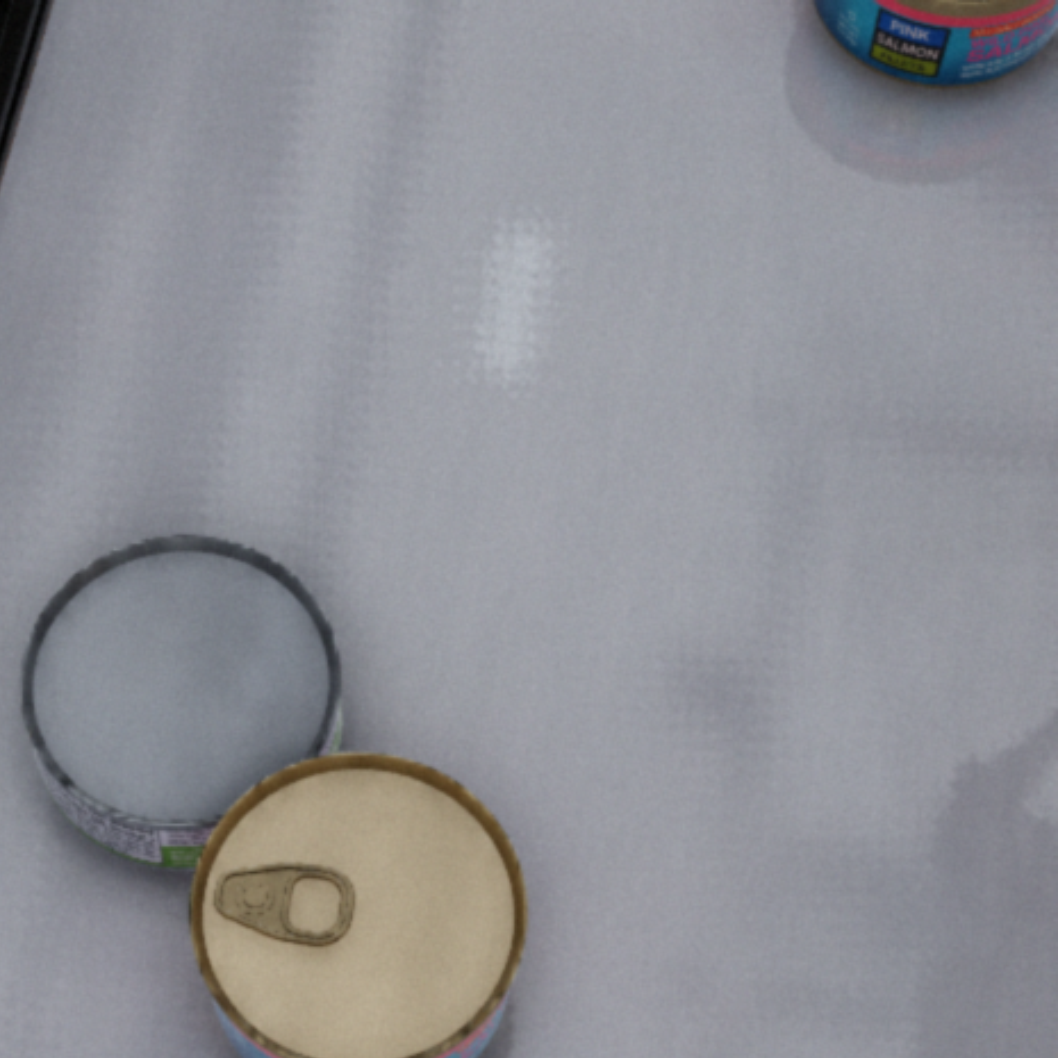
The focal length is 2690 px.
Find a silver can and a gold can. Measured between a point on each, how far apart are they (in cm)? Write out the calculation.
Silver can: at (121, 663), depth ≈ 71.8 cm
Gold can: at (444, 1056), depth ≈ 66.3 cm
Difference across the image ≈ 12.6 cm
Depth difference = 71.8 − 66.3 = 5.5 cm
Straight-line distance = √(difference across the image² + depth difference²) = √(12.6² + 5.5²) = 13.7 cm
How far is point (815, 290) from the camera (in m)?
0.81
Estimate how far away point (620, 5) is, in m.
0.86
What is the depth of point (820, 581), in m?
0.76
